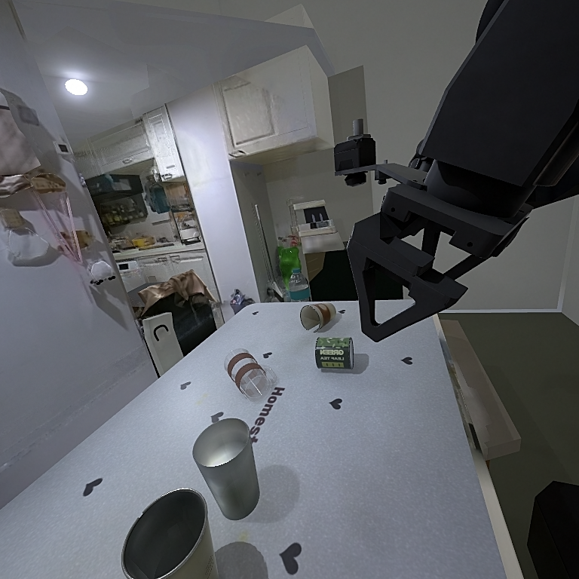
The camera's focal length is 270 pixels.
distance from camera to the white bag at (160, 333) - 1323 mm
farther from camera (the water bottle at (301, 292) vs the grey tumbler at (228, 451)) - the water bottle
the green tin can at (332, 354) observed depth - 589 mm
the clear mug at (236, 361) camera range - 608 mm
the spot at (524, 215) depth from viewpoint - 164 mm
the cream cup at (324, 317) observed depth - 801 mm
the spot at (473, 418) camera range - 699 mm
